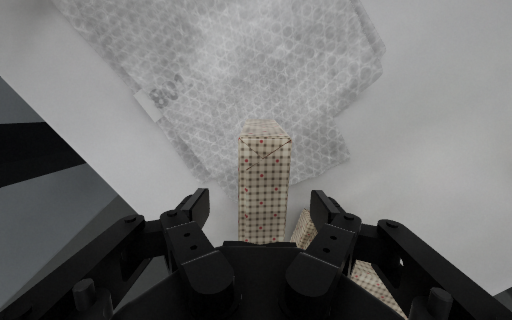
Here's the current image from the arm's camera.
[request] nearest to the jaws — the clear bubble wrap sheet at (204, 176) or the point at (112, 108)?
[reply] The clear bubble wrap sheet at (204, 176).
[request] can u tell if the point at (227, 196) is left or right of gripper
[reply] Left.
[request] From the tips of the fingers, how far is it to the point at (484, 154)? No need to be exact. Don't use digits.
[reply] Twenty-six centimetres.
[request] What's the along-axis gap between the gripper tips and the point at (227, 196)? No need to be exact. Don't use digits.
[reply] Eight centimetres.
